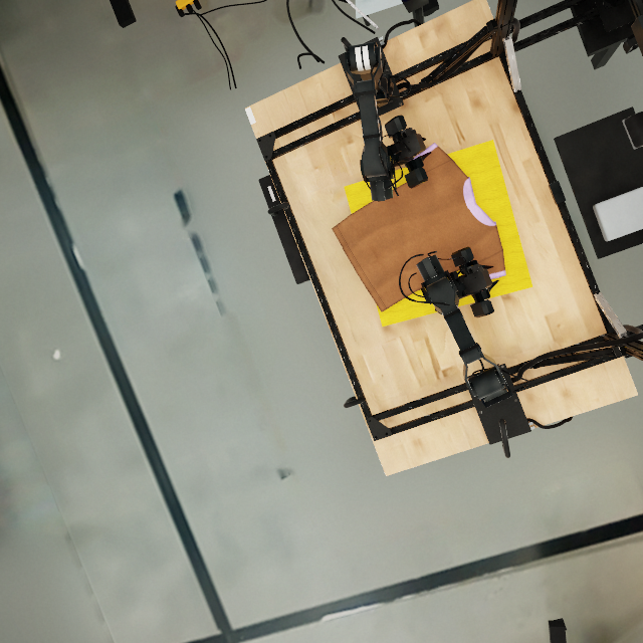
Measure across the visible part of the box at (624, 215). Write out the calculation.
Actual size ≈ 10.9 cm
Opposite edges: (617, 196), (630, 232)
Size in pixels = √((630 − 617)² + (232 − 196)²) = 38 px
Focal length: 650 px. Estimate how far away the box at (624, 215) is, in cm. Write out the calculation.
Depth = focal length × actual size ÷ size in pixels = 650 × 10.9 ÷ 38 = 186.4 cm
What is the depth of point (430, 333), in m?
1.98
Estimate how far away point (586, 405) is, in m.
1.90
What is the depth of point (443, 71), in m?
1.82
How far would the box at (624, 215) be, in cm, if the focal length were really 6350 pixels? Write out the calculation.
Depth = focal length × actual size ÷ size in pixels = 6350 × 10.9 ÷ 38 = 1821.4 cm
